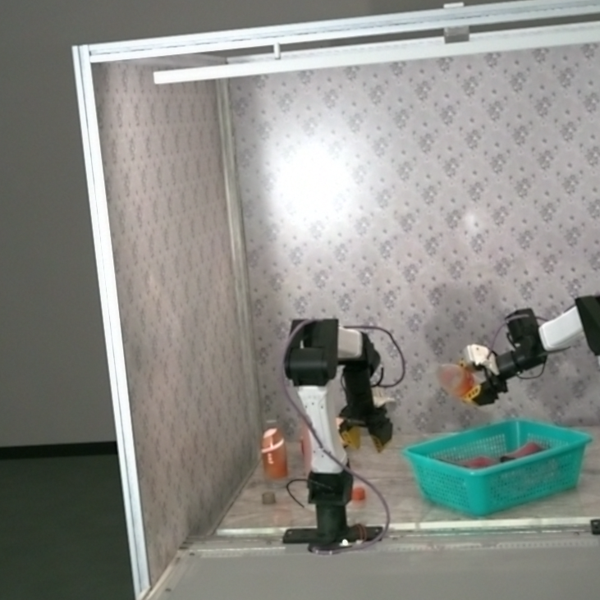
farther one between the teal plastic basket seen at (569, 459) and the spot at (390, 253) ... spot at (390, 253)
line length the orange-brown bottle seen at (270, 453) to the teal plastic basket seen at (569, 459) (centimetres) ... 67
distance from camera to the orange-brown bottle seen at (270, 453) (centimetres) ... 289
